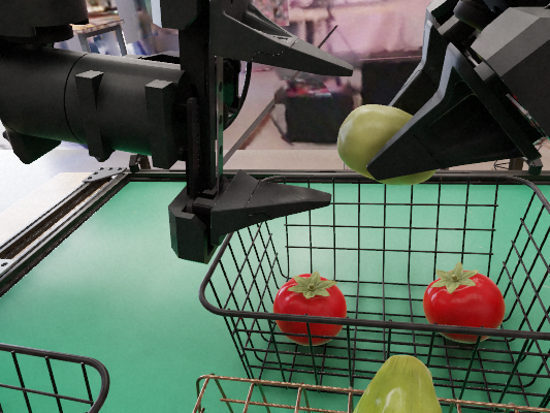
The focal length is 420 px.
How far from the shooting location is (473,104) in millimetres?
194

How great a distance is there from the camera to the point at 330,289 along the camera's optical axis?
15.77 inches

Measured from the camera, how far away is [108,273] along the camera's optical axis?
56.4 cm

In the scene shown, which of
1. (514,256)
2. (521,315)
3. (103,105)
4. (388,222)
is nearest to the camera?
(103,105)

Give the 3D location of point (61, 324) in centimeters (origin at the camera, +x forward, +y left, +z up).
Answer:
(48.6, 24.5, -13.5)

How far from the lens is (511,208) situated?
0.599m

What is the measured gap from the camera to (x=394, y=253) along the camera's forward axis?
1.760ft

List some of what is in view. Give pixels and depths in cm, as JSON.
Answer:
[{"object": "copper-coloured wire basket", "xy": [302, 384], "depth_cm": 23.9}]

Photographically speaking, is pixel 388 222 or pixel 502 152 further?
pixel 388 222

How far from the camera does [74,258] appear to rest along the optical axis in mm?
603

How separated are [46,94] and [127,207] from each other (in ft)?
1.647

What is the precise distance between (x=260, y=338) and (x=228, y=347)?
34 mm

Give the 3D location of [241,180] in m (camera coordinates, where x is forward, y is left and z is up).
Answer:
(0.289, 0.023, 0.018)

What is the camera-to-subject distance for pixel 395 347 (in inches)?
16.07

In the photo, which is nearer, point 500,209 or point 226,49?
point 226,49

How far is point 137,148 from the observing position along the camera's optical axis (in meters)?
0.251

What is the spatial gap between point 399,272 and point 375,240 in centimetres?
7.2

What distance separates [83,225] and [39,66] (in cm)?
48.5
